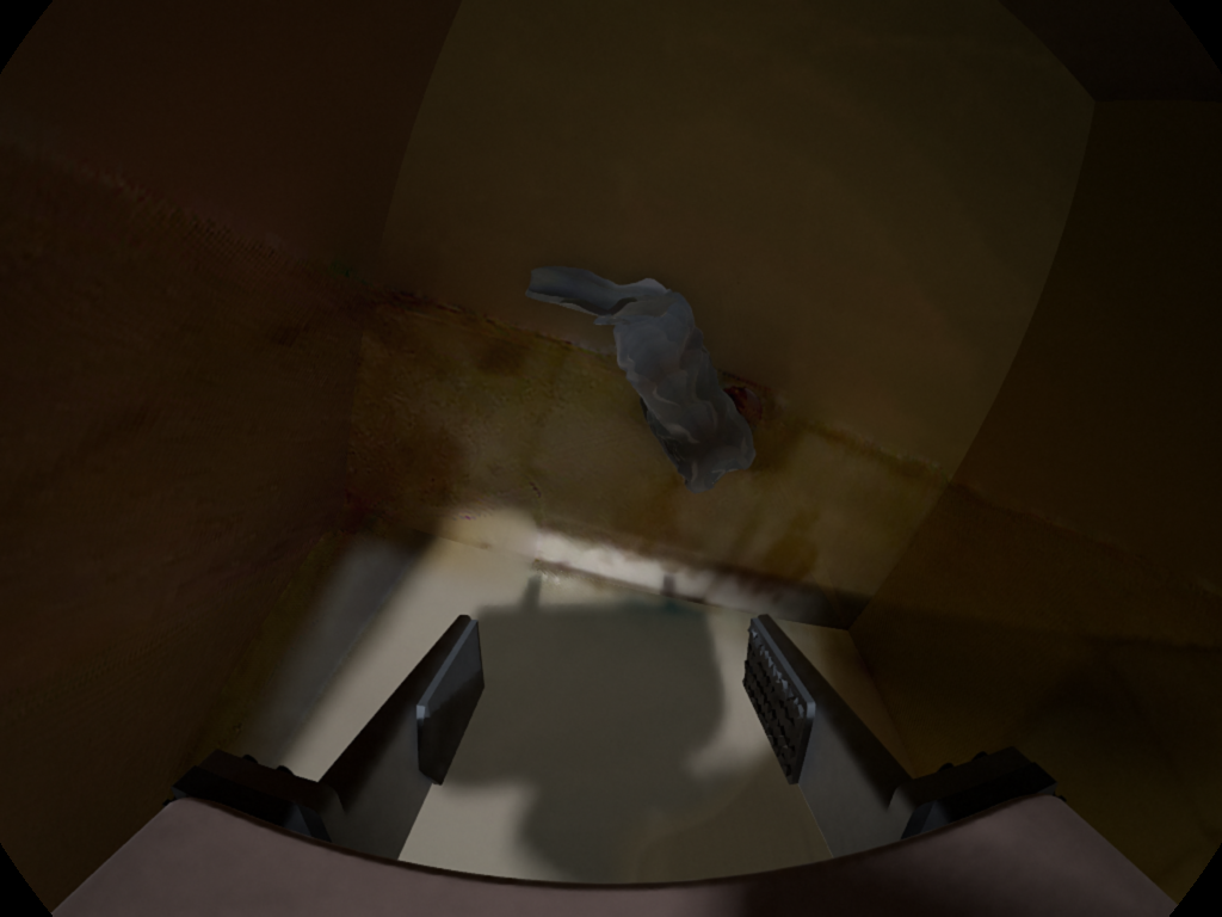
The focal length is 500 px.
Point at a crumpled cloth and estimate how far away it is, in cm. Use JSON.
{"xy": [661, 375], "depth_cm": 23.5}
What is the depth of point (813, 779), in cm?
8.7
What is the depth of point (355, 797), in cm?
6.2
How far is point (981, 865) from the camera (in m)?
0.032
